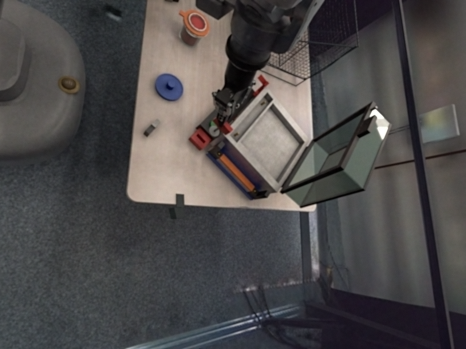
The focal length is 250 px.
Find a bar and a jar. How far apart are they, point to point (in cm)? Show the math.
Bar: pixel (219, 146), depth ~ 58.2 cm
Jar: pixel (184, 37), depth ~ 64.8 cm
Offset in the image plane ~ 31.0 cm
Depth offset = 64.8 - 58.2 = 6.6 cm
Total distance = sqrt(offset in the image plane**2 + depth offset**2) = sqrt(31.0**2 + 6.6**2) = 31.7 cm
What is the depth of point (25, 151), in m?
0.79
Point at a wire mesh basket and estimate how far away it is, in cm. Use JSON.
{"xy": [281, 69], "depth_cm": 78.5}
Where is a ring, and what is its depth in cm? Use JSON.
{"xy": [185, 14], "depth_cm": 61.3}
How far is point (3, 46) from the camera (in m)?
0.71
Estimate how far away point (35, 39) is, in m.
0.82
